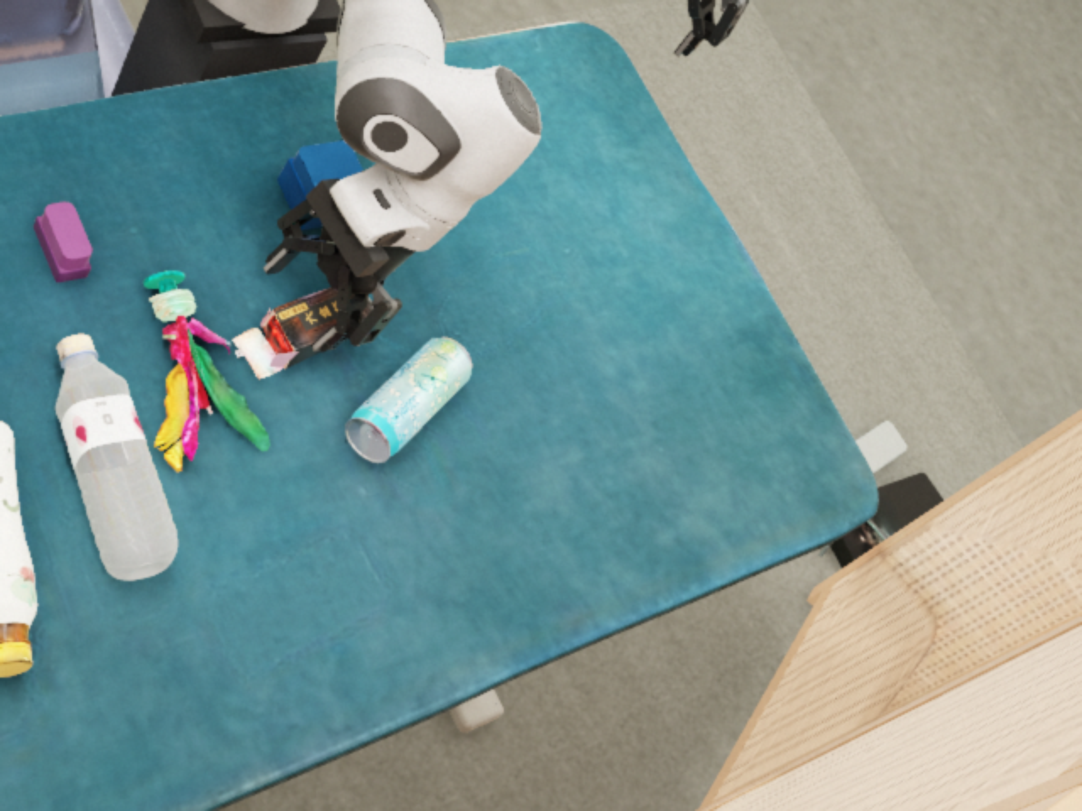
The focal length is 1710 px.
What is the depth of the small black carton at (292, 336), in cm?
168.2
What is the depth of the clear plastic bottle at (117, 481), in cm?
157.1
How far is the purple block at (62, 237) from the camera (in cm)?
160.3
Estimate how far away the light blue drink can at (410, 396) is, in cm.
175.6
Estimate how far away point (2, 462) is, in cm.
145.8
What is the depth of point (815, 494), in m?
1.923
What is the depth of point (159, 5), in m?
1.932
